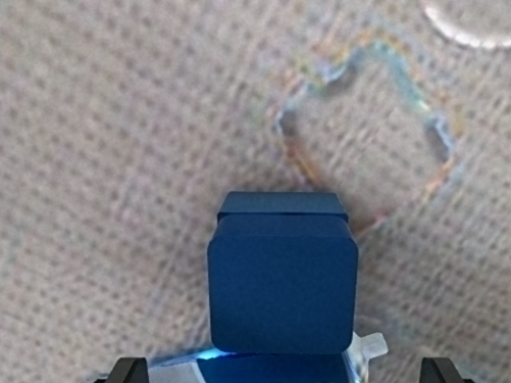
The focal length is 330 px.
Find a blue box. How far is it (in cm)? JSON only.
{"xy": [254, 278], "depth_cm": 13.6}
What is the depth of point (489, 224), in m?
0.187
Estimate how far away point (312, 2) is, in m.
0.161
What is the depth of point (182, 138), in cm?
17.6
